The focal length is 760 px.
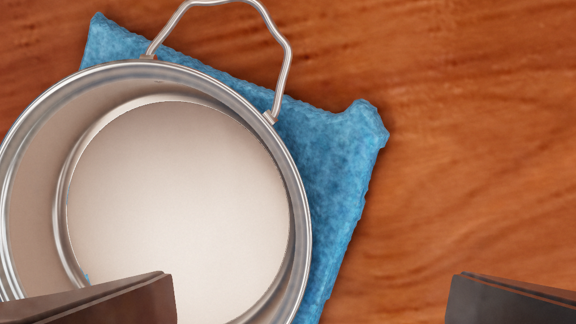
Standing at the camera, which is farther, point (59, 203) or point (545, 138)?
point (59, 203)

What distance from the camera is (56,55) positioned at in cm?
26.6

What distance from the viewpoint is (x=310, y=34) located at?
0.245 m

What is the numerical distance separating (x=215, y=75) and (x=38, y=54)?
70mm

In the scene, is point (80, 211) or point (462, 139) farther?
point (80, 211)

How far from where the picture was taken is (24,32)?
0.269 meters

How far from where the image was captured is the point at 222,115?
24.4cm

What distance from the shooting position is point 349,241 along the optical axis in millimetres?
242

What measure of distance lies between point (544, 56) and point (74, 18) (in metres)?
0.156

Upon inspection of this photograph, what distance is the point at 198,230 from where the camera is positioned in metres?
0.249

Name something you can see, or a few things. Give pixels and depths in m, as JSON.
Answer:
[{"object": "silver pot", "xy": [177, 209], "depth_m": 0.250}]

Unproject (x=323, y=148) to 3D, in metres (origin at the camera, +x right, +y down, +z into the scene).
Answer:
(0.011, -0.004, 0.235)

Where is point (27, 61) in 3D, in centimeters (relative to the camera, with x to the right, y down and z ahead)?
(-9.2, -3.6, 26.9)

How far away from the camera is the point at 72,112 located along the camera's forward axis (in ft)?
0.779

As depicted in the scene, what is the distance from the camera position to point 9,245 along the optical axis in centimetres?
23.5

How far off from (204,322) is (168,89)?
7.7cm

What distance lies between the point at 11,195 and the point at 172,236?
5.2 centimetres
